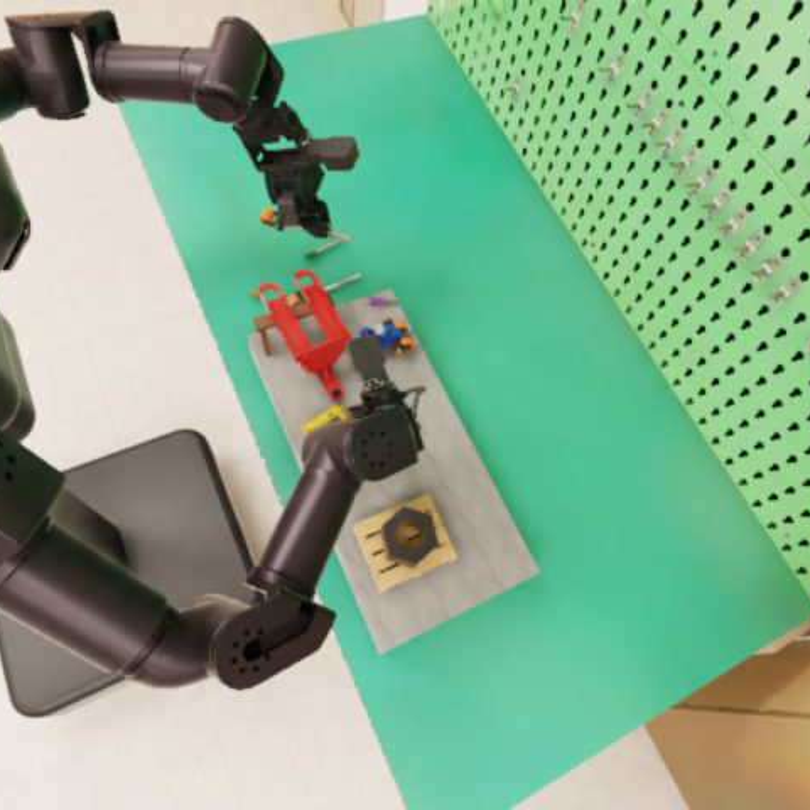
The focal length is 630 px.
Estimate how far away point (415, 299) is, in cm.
141.6
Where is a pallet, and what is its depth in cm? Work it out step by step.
Location: (368, 550)
Opposite edges: (366, 559), (441, 525)
Size in pixels = √((441 - 366)² + (559 - 525)²) = 82 px
Real size ≈ 14.3 cm
Distance = focal length · real size / size in pixels = 630 · 14.3 / 82 = 109.9 cm
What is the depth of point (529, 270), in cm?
149.4
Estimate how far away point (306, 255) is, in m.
1.401
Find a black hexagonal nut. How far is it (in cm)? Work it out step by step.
Location: (409, 513)
Opposite edges: (386, 559), (431, 514)
Size in pixels = √((431 - 386)² + (559 - 514)²) = 64 px
Real size ≈ 10.3 cm
Distance = focal length · real size / size in pixels = 630 · 10.3 / 64 = 101.4 cm
